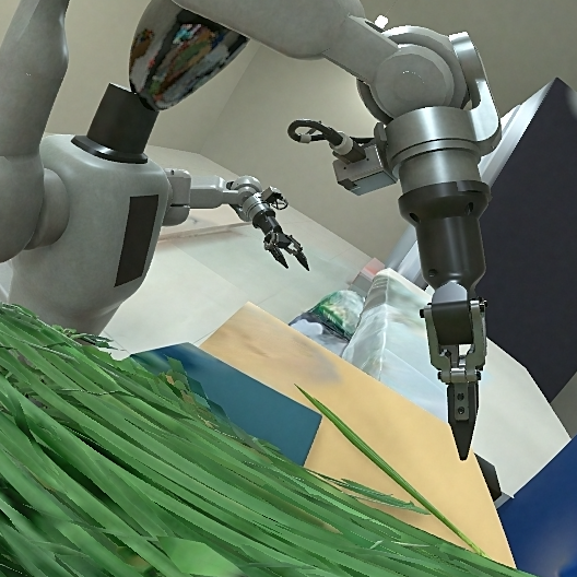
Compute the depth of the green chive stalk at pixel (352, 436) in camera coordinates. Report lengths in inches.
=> ~11.7 inches
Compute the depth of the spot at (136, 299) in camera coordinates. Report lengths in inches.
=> ~68.2 inches
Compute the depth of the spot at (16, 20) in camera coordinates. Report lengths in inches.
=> ~9.8 inches
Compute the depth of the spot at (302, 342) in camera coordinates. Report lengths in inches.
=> ~16.1 inches
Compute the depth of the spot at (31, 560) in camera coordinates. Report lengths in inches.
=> ~2.5 inches
